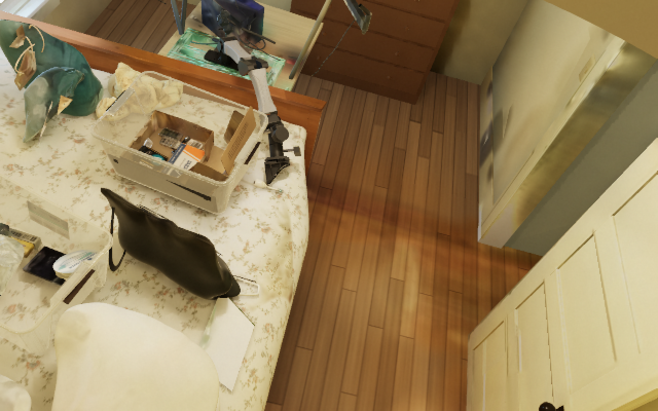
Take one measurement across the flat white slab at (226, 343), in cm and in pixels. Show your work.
True size: about 15.0 cm
Endpoints: (202, 335), (245, 350)
Size in pixels = sqrt((245 - 202)^2 + (350 - 335)^2) = 46 px
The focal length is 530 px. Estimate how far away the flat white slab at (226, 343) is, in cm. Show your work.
Depth = focal length * true size / size in pixels = 530 * 15.0 / 46 = 172.8 cm
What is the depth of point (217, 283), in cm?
168.3
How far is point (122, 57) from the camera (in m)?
2.314
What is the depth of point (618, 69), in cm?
212.3
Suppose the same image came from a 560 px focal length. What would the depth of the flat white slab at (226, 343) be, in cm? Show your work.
Depth = focal length * true size / size in pixels = 560 * 15.0 / 46 = 182.6 cm
